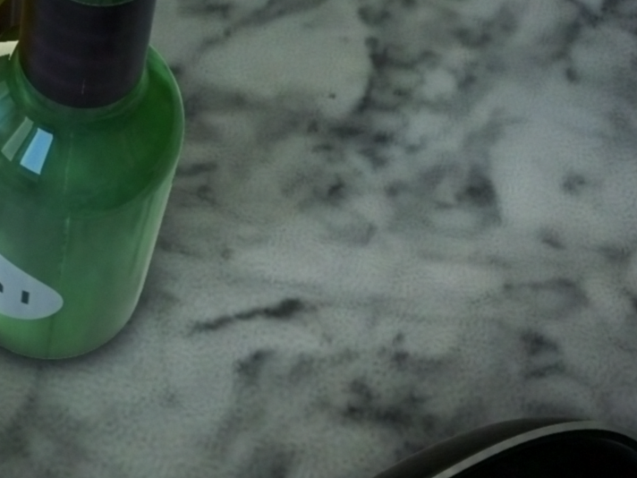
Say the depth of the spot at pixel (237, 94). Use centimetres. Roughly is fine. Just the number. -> 46
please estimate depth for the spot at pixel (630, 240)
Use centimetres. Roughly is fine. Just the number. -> 47
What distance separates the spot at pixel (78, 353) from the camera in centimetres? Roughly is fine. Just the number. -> 41
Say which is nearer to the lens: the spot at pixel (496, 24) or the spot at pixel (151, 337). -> spot at pixel (151, 337)
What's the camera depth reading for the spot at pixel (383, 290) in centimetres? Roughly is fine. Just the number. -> 44
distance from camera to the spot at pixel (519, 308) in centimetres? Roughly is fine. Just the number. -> 45
